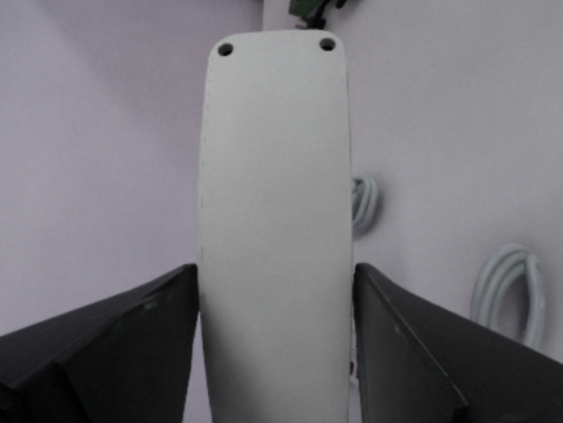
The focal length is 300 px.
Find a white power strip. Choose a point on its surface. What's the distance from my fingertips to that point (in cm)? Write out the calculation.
Where the fingertips would meet: pixel (278, 306), depth ≈ 10.3 cm
White power strip: pixel (263, 389), depth ≈ 9.0 cm
Forward = object depth − fingertip depth = 9.0 − 10.3 = -1.3 cm
Right of the fingertips ≈ -0.5 cm
Down from the fingertips ≈ 2.6 cm
Total distance = √(forward² + right² + down²) = √((-1.3)² + (-0.5)² + 2.6²) = 2.9 cm
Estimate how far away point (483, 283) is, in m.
0.130
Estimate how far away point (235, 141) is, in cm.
9.2
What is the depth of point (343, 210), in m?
0.091
